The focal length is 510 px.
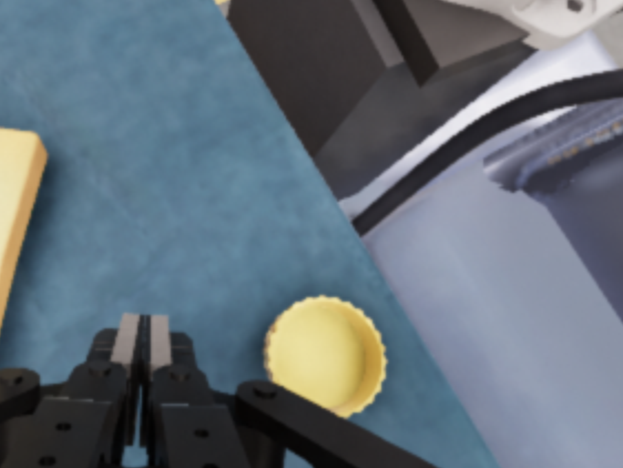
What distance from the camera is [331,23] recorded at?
0.29 meters

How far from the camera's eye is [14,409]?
0.286 feet

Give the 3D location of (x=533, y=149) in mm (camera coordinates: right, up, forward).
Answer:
(145, 58, 427)

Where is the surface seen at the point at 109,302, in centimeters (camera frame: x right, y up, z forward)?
(-8.5, -2.9, 19.9)

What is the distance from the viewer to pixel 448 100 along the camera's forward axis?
0.40 metres

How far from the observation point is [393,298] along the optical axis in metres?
0.24

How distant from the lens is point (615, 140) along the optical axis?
34.7 centimetres

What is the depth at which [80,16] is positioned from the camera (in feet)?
0.73

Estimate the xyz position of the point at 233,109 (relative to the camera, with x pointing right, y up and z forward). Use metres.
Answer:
(-0.039, 0.056, 0.236)

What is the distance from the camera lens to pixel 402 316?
0.24 meters

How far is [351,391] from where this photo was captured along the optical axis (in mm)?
220

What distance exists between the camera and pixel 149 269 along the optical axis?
207 mm
